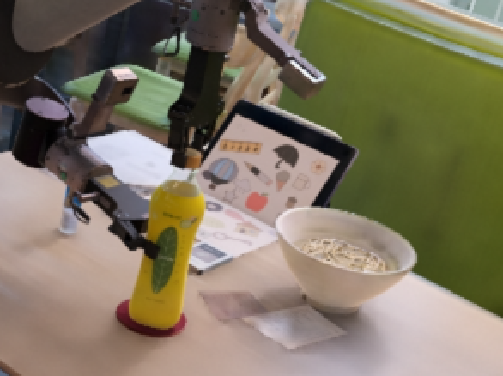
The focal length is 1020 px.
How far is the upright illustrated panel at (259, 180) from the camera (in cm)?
179.1
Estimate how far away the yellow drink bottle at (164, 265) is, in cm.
132.2
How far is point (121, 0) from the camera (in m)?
0.823
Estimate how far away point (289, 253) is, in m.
1.399
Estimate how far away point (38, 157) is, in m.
1.370
